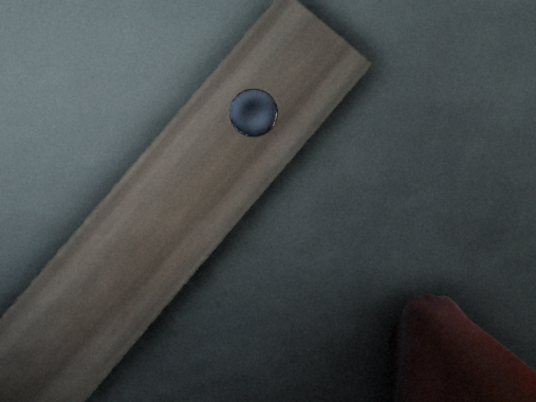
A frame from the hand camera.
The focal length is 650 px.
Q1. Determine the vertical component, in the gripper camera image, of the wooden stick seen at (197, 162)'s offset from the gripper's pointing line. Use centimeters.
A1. 2.8 centimeters up

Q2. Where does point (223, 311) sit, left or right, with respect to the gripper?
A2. right

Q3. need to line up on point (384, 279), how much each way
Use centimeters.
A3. 3.9 centimeters to the right and 0.8 centimeters up

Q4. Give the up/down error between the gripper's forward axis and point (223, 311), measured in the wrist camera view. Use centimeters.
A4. 0.3 centimeters up

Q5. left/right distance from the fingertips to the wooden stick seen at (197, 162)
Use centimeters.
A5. 0.8 centimeters to the right

